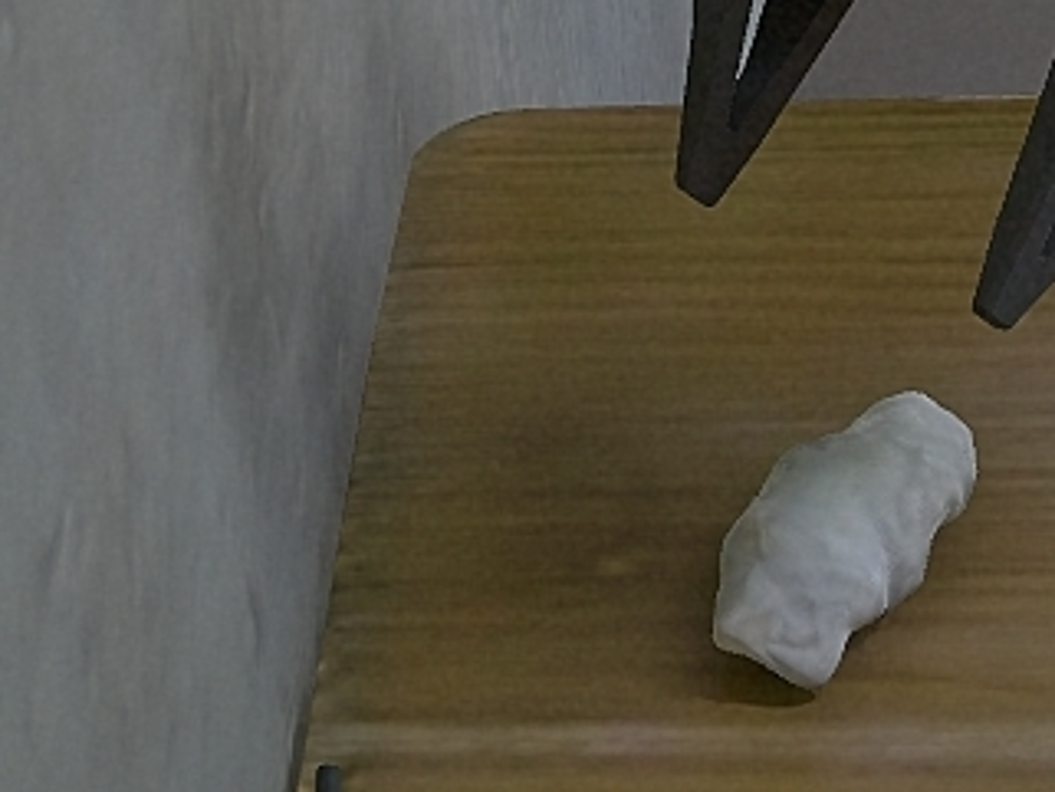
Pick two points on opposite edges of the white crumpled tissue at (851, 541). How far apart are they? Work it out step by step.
Real size ≈ 3.8 cm
Opposite edges: (766, 482), (916, 586)
Size in the image = √((916 - 766)² + (586 - 482)²) = 183 px
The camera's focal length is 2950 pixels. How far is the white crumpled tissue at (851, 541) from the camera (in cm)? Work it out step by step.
Distance = focal length · real size / size in the image = 2950 · 3.8 / 183 = 61.3 cm
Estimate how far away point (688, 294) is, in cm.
71.3
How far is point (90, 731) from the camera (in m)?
0.480
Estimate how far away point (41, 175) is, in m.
0.460
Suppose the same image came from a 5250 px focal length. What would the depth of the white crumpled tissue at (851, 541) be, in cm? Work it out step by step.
Distance = focal length · real size / size in the image = 5250 · 3.8 / 183 = 109.0 cm
